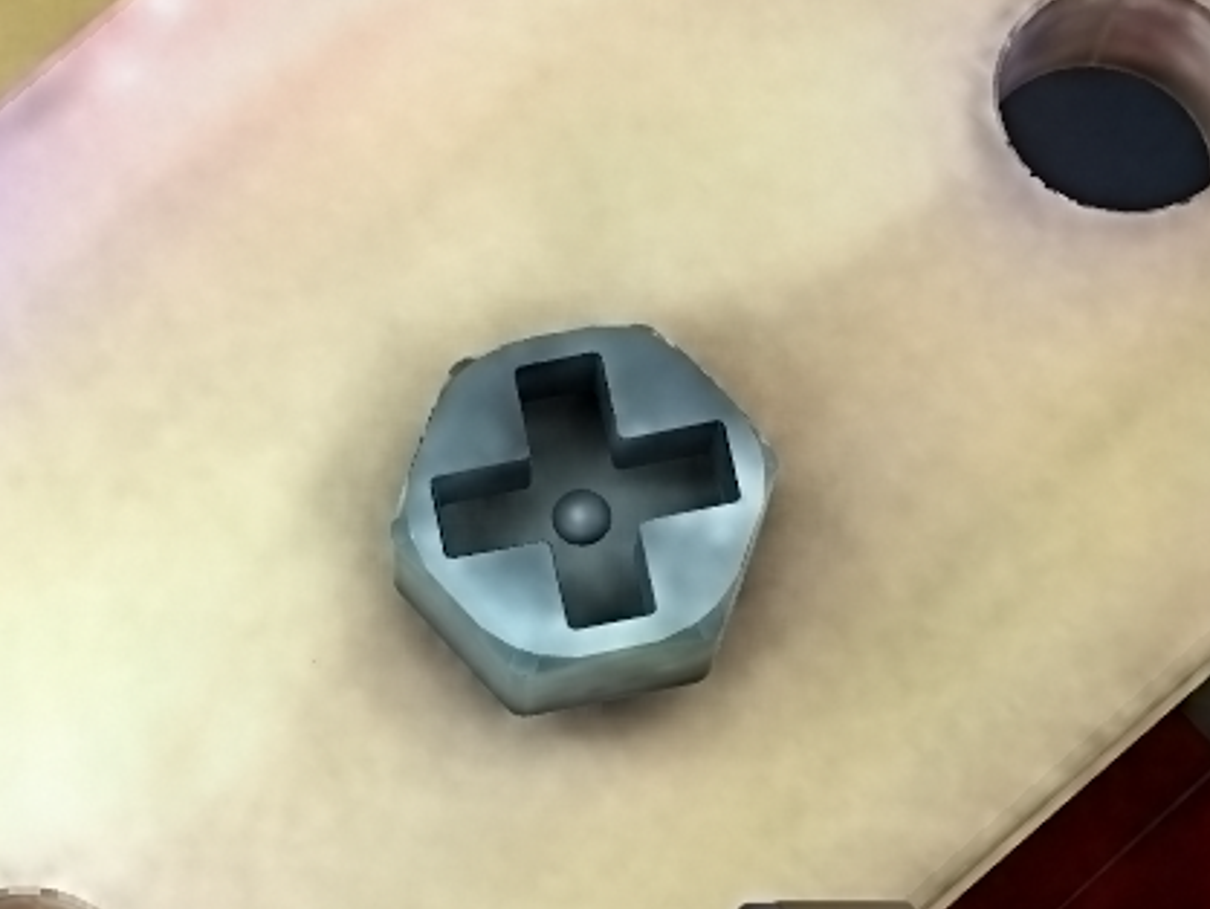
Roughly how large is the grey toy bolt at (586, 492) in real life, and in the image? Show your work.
Real span ≈ 2.1 cm
Opposite edges: (510, 711), (646, 324)
Span in pixels = √((646 − 510)² + (711 − 324)²) = 410 px
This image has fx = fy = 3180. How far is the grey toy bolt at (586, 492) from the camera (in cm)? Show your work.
Depth = focal length × real span ÷ span in pixels = 3180 × 2.1 ÷ 410 = 16.3 cm
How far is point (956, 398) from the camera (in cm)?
17.5
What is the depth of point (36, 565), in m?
0.18
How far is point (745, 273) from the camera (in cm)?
17.7
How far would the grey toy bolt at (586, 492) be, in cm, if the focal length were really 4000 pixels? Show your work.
Depth = focal length × real span ÷ span in pixels = 4000 × 2.1 ÷ 410 = 20.5 cm
